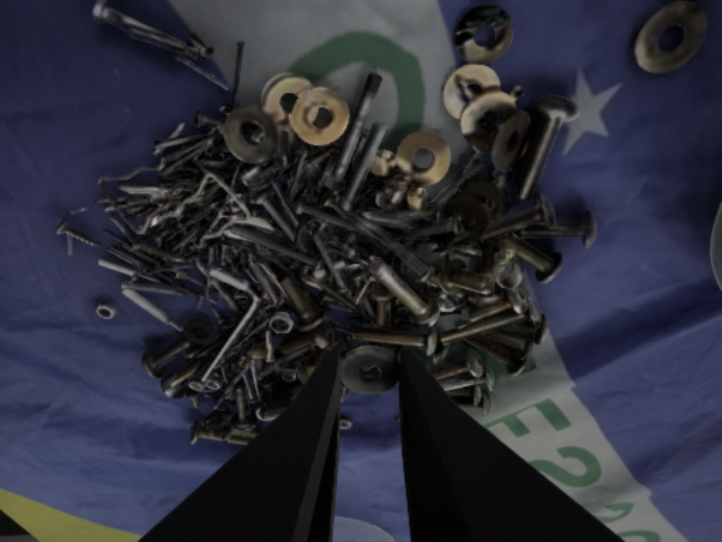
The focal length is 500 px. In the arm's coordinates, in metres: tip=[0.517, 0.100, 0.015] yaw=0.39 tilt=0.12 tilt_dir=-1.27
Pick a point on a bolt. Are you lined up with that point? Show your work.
Bolt: at (425, 314)
Where the gripper would land: (369, 249)
Error right in the picture ≈ 0.020 m
Error up in the picture ≈ -0.021 m
Picture right, in the arm's axes = (cos(yaw), sin(yaw)) = (cos(0.39), sin(0.39)) = (0.925, 0.380)
Picture up, in the arm's axes = (-sin(yaw), cos(yaw)) = (-0.380, 0.925)
Move = error right × picture right + error up × picture up = 0.020 × (0.925, 0.380) + (-0.021) × (-0.380, 0.925) = (0.026, -0.012) m
Target = tip + move = (0.517, 0.100) + (0.026, -0.012) = (0.543, 0.088) m
Length of the move = √(0.026² + (-0.012)²) = 0.029 m
Lined up (within 0.02 m)? 0.029 ≥ 0.02, so no
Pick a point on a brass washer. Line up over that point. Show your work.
Brass washer: at (666, 19)
Where the gripper would land: (369, 249)
Error right in the picture ≈ 0.074 m
Error up in the picture ≈ 0.073 m
Picture right, in the arm's axes = (cos(yaw), sin(yaw)) = (cos(0.39), sin(0.39)) = (0.925, 0.380)
Picture up, in the arm's axes = (-sin(yaw), cos(yaw)) = (-0.380, 0.925)
Move = error right × picture right + error up × picture up = 0.074 × (0.925, 0.380) + 0.073 × (-0.380, 0.925) = (0.041, 0.096) m
Target = tip + move = (0.517, 0.100) + (0.041, 0.096) = (0.558, 0.196) m
Length of the move = √(0.041² + 0.096²) = 0.104 m
Already lined up (within 0.02 m)? 0.104 ≥ 0.02, so no
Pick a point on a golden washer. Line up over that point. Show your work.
Golden washer: at (436, 143)
Where the gripper would land: (369, 249)
Error right in the picture ≈ 0.020 m
Error up in the picture ≈ 0.040 m
Picture right, in the arm's axes = (cos(yaw), sin(yaw)) = (cos(0.39), sin(0.39)) = (0.925, 0.380)
Picture up, in the arm's axes = (-sin(yaw), cos(yaw)) = (-0.380, 0.925)
Move = error right × picture right + error up × picture up = 0.020 × (0.925, 0.380) + 0.040 × (-0.380, 0.925) = (0.003, 0.045) m
Target = tip + move = (0.517, 0.100) + (0.003, 0.045) = (0.520, 0.145) m
Length of the move = √(0.003² + 0.045²) = 0.045 m
Already lined up (within 0.02 m)? 0.045 ≥ 0.02, so no
